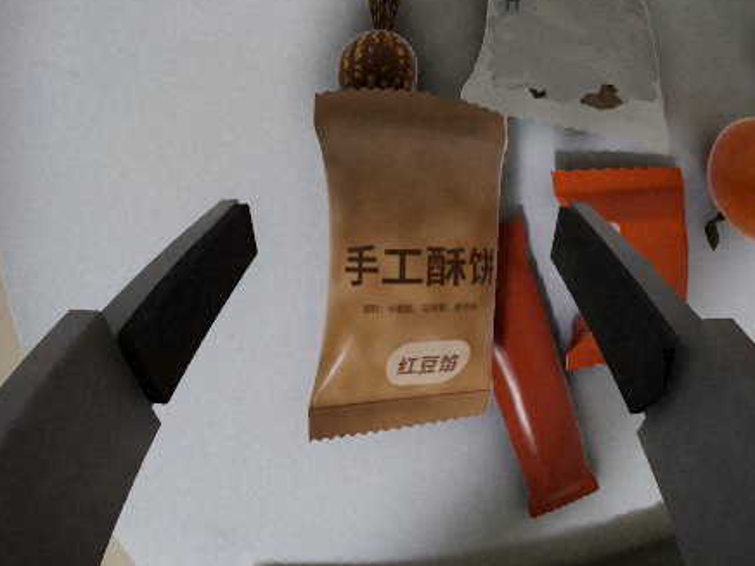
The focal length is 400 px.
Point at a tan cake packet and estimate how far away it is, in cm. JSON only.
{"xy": [428, 218], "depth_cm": 8.1}
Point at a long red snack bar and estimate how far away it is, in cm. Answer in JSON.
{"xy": [529, 411], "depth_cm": 12.4}
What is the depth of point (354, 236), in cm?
7.9
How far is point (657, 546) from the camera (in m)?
0.146
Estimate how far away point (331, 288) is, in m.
0.082
